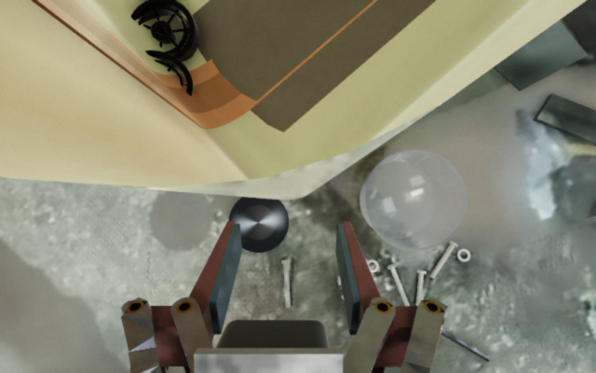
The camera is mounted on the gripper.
For the clear plastic container, is its width over 0.044 metres? Write 1 for yes and 0 for no. 1
